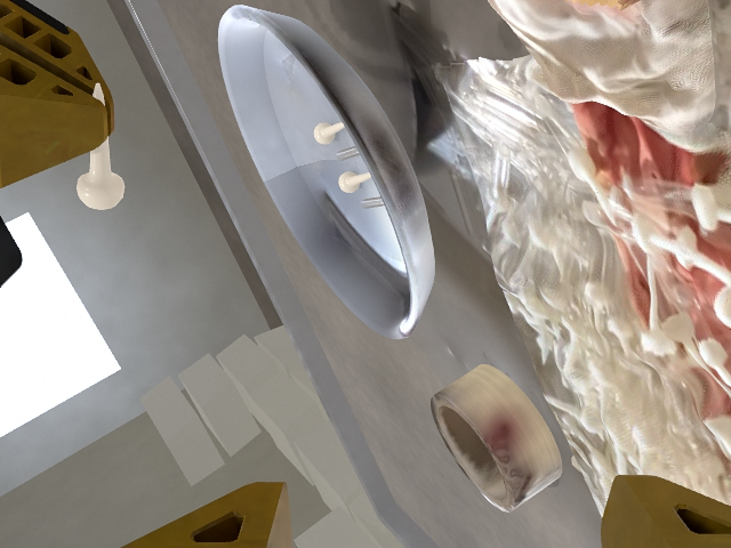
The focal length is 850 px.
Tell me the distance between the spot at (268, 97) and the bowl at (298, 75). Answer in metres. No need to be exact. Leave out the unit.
0.06

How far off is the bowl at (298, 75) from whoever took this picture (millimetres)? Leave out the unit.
630

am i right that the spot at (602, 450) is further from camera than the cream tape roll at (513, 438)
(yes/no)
no

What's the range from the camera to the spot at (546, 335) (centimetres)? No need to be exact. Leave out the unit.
45

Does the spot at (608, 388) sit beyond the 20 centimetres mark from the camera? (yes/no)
yes

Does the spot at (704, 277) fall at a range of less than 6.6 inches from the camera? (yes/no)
no

